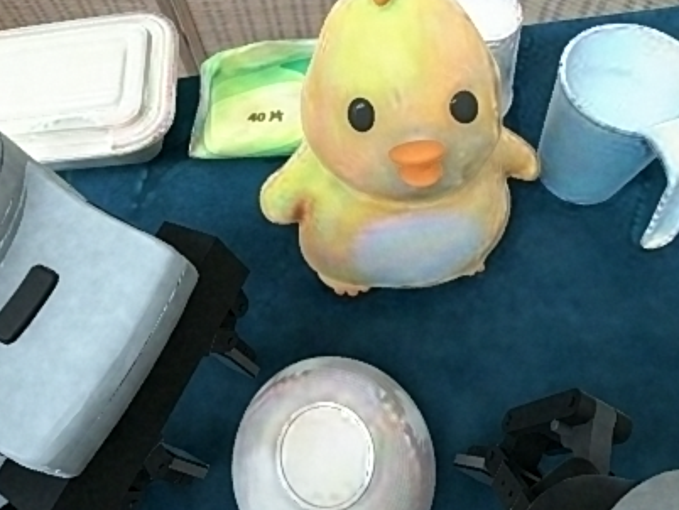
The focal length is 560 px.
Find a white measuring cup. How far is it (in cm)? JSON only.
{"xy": [634, 86], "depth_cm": 36.1}
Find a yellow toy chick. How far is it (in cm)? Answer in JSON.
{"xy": [424, 112], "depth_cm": 24.2}
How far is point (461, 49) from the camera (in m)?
0.24
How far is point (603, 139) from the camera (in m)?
0.31
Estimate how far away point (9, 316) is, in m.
0.15
